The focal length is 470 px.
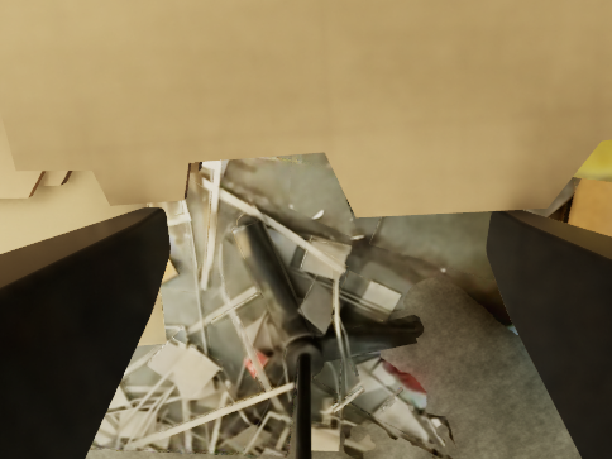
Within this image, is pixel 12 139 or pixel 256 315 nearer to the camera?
pixel 12 139

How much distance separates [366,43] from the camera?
7.8 cm

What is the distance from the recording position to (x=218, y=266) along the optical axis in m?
0.933

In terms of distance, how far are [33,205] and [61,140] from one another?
0.046 metres

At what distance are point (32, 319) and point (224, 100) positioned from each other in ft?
0.149

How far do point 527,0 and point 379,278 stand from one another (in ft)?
2.880

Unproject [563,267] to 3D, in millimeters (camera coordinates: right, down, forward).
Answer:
(38, 6, 69)

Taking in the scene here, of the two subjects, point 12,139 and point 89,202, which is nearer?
point 12,139

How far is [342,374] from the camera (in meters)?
0.967

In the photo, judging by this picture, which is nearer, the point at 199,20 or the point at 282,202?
the point at 199,20

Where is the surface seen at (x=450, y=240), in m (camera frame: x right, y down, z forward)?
(0.279, 0.021, 0.894)

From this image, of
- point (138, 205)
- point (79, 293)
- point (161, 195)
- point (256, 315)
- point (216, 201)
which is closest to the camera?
point (79, 293)

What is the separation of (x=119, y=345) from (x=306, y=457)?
0.706 metres

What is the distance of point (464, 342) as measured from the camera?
978 mm

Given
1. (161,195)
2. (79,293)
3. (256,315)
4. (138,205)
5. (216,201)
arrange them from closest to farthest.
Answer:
1. (79,293)
2. (161,195)
3. (138,205)
4. (216,201)
5. (256,315)

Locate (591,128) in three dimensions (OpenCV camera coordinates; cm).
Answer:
(5.1, -1.8, 8.1)

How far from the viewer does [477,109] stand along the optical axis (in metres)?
0.081

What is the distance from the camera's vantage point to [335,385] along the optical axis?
3.341 ft

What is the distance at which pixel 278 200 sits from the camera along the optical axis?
0.886 metres

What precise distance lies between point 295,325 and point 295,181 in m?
0.287

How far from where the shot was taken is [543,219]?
0.081m

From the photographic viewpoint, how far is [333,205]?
879mm

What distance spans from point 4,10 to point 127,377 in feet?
3.342
